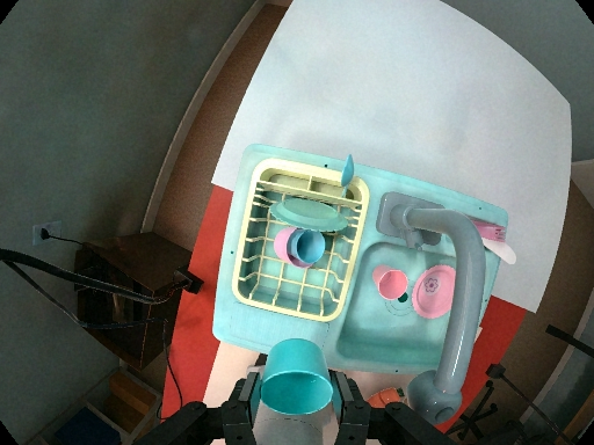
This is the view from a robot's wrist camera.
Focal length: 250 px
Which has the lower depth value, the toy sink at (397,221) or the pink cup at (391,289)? the toy sink
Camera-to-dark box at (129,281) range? 698 millimetres
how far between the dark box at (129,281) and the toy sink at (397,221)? 848 millimetres
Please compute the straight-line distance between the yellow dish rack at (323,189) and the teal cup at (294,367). 227 millimetres
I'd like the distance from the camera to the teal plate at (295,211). 259 millimetres
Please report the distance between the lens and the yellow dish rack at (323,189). 313 millimetres
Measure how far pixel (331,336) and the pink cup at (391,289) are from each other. 107 millimetres
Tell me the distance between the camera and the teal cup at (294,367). 131 millimetres
